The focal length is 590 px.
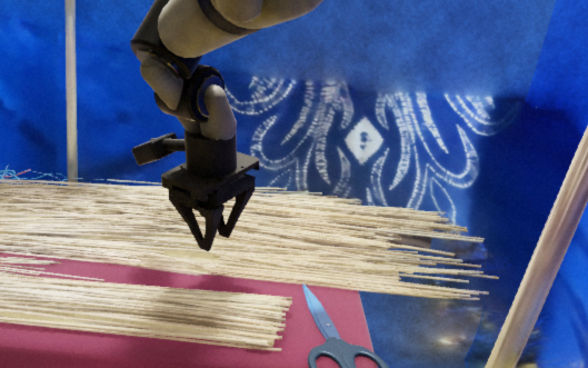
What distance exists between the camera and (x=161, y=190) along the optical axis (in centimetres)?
89.2

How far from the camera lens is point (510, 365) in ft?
2.393

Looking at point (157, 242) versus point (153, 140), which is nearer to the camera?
point (153, 140)

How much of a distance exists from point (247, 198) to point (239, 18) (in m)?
0.354

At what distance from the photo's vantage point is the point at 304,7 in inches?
14.26

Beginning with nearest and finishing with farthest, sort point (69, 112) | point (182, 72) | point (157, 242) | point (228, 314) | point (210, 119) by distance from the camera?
point (182, 72)
point (210, 119)
point (228, 314)
point (157, 242)
point (69, 112)

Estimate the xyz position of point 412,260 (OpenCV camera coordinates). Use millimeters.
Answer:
(160, 103, 793)

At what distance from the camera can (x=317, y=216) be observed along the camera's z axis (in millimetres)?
871

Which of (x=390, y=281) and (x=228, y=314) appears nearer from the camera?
(x=228, y=314)

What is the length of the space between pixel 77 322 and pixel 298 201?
382mm

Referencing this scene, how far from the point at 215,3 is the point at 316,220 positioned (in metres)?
0.497

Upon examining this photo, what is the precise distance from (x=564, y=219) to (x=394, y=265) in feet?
0.725

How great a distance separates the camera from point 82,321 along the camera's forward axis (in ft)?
2.045

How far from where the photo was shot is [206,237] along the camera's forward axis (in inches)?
26.82

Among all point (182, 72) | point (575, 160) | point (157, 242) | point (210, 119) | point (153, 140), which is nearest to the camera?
point (182, 72)

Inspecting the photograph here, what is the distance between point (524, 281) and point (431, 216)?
0.609 ft

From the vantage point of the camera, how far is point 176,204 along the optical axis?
2.189 feet

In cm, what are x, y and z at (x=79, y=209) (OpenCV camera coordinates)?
(-30.9, 3.7, 84.5)

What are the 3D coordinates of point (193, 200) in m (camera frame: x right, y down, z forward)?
(-0.110, 0.018, 0.645)

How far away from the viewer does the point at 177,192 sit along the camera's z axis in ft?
2.154

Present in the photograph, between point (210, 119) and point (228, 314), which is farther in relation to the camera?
point (228, 314)

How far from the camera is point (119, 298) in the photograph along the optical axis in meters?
0.648

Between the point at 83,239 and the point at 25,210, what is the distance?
0.122 metres
